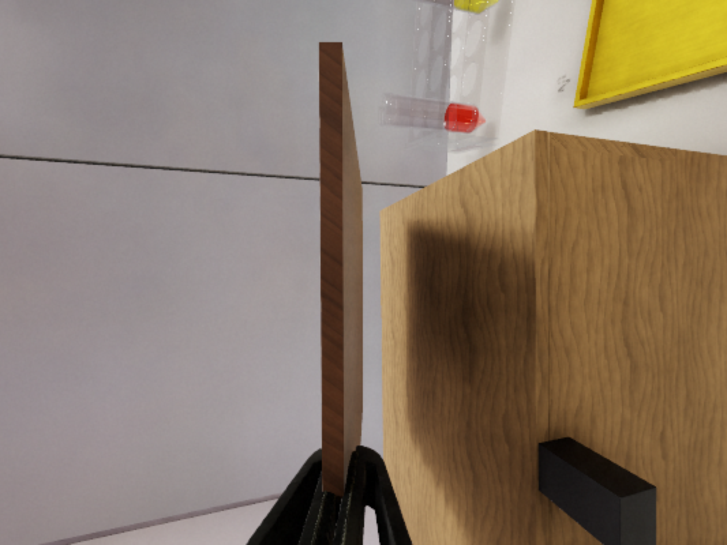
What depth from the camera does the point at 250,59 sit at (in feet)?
1.20

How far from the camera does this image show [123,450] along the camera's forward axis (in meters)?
0.37

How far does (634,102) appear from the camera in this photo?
0.21 m

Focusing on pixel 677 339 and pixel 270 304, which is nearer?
pixel 677 339

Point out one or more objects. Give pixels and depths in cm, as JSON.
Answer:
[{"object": "brown square board", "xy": [338, 408], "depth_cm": 7.3}, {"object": "clear test tube rack", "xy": [487, 49], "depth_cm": 33.8}]

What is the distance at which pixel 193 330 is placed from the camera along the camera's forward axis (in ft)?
1.24

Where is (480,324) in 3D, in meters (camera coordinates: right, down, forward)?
(0.055, 0.025, 0.150)

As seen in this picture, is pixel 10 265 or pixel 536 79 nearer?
pixel 536 79

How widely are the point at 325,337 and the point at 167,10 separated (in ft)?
1.43

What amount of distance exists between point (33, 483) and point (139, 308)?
0.21 metres

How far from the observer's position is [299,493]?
0.08 metres

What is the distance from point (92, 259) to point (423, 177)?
390mm

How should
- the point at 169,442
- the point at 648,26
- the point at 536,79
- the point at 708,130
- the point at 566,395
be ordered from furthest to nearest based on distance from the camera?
the point at 169,442, the point at 536,79, the point at 648,26, the point at 708,130, the point at 566,395

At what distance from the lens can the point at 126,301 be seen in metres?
0.36

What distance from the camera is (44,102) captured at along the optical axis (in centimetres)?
32.3

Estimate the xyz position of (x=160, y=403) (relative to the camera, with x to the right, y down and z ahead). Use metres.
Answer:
(-0.230, 0.150, 0.376)

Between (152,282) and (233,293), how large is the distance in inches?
3.30

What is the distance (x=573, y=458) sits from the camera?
0.11 metres
